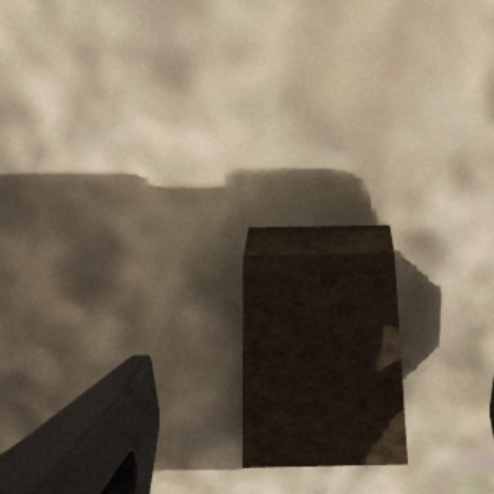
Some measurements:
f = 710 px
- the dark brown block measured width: 2.8 centimetres.
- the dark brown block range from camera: 13.0 centimetres.
